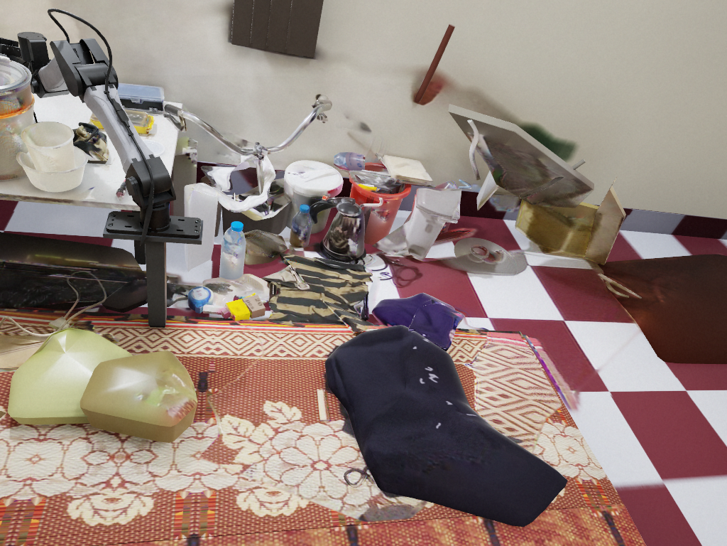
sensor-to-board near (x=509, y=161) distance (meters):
1.8
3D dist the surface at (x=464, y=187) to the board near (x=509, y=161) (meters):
0.3
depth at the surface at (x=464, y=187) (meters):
2.1
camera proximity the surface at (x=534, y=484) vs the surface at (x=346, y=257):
surface at (x=534, y=484)
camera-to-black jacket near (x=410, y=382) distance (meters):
1.4
